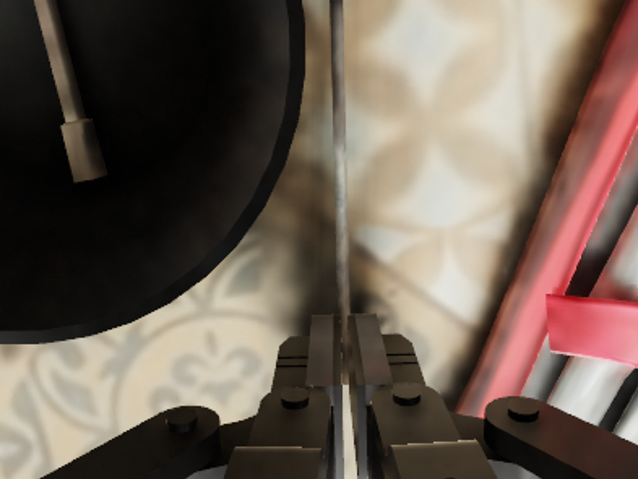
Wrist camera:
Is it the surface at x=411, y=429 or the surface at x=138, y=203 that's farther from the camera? the surface at x=138, y=203
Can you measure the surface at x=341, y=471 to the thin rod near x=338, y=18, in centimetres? roughly 9.0 cm
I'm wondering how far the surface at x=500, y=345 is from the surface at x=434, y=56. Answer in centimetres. roughly 6.7 cm
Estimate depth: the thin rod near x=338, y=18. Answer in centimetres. roughly 13.8 cm
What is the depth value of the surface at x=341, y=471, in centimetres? roughly 12.7 cm
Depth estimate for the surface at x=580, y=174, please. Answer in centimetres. roughly 14.2 cm
